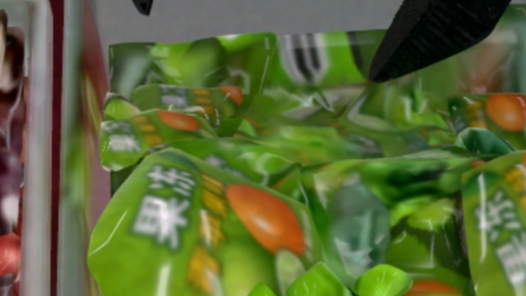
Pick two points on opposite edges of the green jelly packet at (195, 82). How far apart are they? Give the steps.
True size ~ 9.0 cm
Endpoints: (110, 82), (265, 82)
Size in pixels = 265 - 110 = 155 px
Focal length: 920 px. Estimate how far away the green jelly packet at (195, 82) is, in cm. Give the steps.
Distance = focal length * true size / size in pixels = 920 * 9.0 / 155 = 53.4 cm
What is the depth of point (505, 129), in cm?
52.2
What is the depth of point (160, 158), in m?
0.424
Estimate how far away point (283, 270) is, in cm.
40.0
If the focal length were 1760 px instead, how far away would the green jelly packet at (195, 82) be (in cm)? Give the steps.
Distance = focal length * true size / size in pixels = 1760 * 9.0 / 155 = 102.2 cm
